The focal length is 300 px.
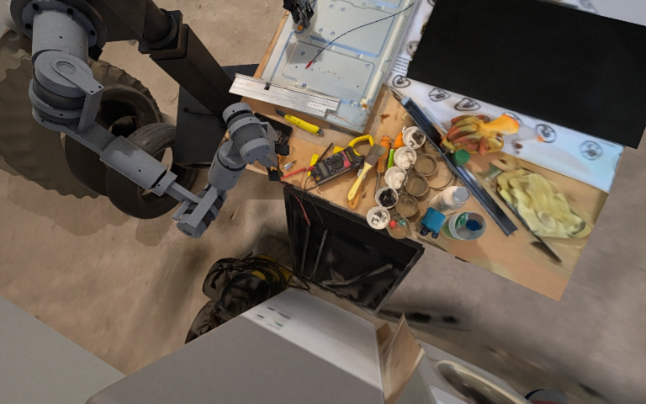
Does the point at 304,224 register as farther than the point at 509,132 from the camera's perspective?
Yes

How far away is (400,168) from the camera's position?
38.93 inches

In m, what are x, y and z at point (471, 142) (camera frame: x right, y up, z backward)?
(0.457, 0.183, -0.926)

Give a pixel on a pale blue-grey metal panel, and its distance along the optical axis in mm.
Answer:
(363, 47), 1080 mm

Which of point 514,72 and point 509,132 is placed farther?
point 514,72

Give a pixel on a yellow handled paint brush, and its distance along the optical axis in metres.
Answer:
(379, 150), 1.005 metres

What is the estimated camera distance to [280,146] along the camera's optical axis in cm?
82.3

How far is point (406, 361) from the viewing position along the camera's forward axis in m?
1.015

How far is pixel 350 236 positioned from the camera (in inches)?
51.24

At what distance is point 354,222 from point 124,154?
0.804m

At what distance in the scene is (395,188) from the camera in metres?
0.975

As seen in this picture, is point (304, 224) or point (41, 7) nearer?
point (41, 7)

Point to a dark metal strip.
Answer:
(478,189)

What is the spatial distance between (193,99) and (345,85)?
105.8 cm

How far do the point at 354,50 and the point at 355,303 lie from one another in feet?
4.515

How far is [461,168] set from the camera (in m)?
0.963

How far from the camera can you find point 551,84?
992 millimetres

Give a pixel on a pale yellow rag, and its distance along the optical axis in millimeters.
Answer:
(522,195), 918 millimeters

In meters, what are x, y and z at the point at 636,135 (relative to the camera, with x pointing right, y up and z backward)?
(0.973, 0.208, -0.933)

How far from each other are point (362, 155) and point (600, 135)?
0.748 m

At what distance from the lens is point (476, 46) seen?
1047 millimetres
